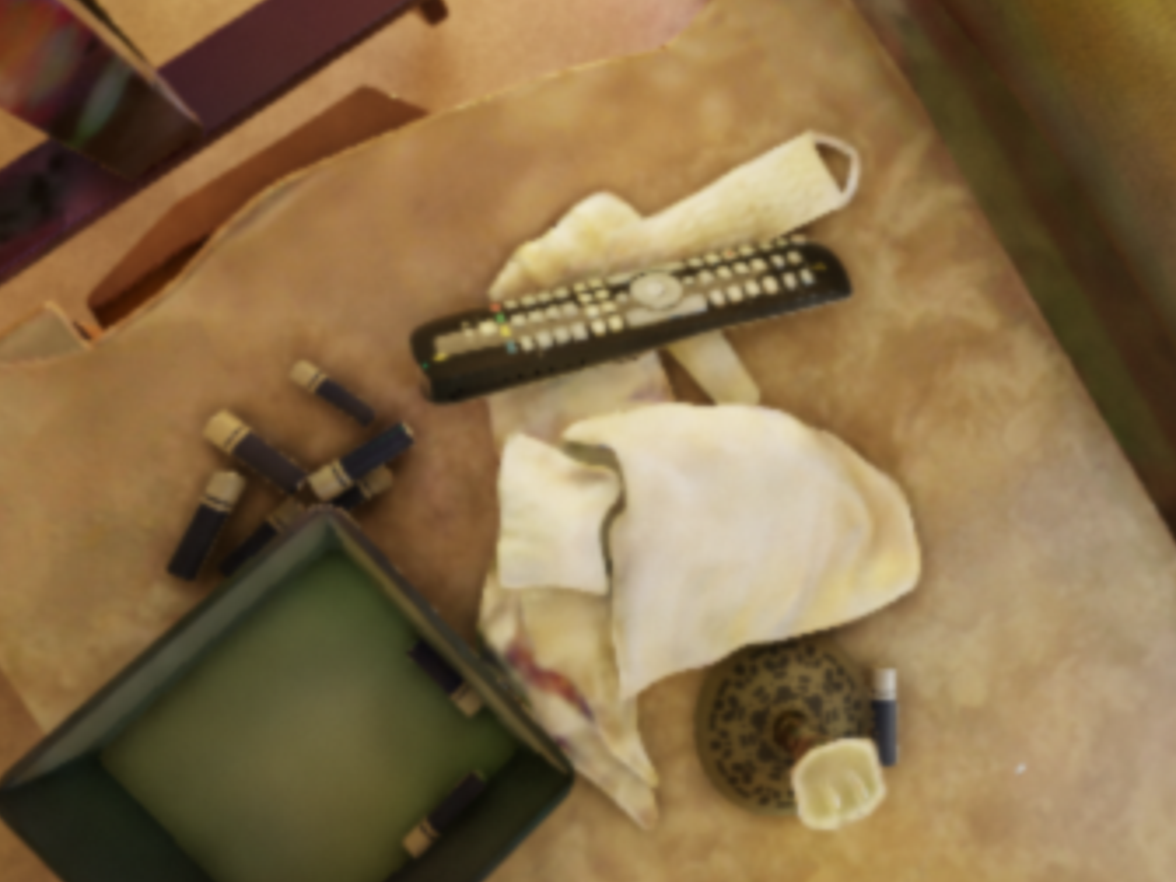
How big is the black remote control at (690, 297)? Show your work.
Physical span ≈ 21.7 cm
Opposite edges: (416, 367), (839, 259)
Span in pixels = √((839 - 416)² + (367 - 259)²) = 437 px
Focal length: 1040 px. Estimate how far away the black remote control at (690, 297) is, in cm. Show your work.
Depth = focal length × physical span / span in pixels = 1040 × 21.7 / 437 = 51.6 cm
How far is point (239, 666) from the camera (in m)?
0.486
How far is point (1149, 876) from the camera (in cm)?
58.7
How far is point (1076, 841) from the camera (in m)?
0.579
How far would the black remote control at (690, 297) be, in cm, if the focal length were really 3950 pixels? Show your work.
Depth = focal length × physical span / span in pixels = 3950 × 21.7 / 437 = 196.1 cm
